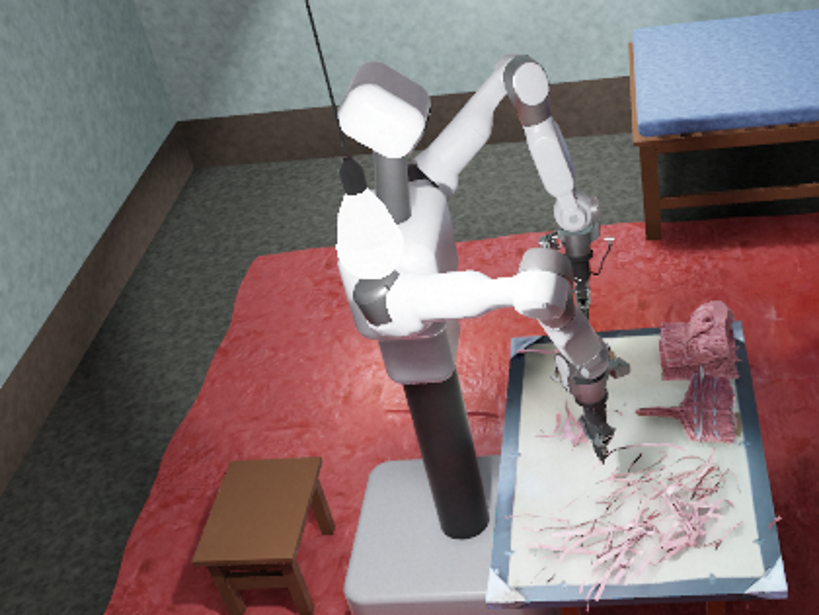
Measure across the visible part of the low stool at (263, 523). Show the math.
True size ~ 36.5 cm
Opposite edges: (261, 459), (265, 587)
Apparent size = sqrt((265 - 261)**2 + (587 - 459)**2) = 128 px
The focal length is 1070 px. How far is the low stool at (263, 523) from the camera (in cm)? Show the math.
Depth = focal length * true size / apparent size = 1070 * 36.5 / 128 = 305.1 cm
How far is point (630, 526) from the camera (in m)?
2.29
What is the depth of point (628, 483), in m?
2.41
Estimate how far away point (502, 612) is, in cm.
258.2
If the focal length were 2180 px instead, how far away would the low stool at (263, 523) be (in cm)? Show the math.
Depth = focal length * true size / apparent size = 2180 * 36.5 / 128 = 621.6 cm
